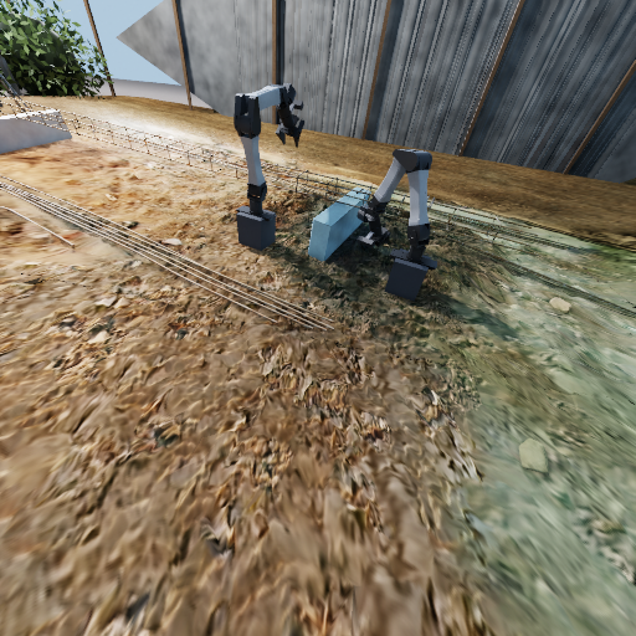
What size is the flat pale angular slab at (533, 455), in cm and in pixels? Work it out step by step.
Actual span: about 8.5 cm
Endpoints: (530, 438), (536, 471)
Apparent span = sqrt((536 - 530)^2 + (471 - 438)^2) = 34 px
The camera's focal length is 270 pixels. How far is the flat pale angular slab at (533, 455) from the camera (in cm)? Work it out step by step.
Depth = focal length * actual span / apparent span = 270 * 8.5 / 34 = 67.5 cm
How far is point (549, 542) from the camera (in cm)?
57.7
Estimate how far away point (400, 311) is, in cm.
110.5
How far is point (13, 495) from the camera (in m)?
0.53
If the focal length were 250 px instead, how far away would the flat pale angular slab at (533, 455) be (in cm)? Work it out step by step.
Depth = focal length * actual span / apparent span = 250 * 8.5 / 34 = 62.5 cm
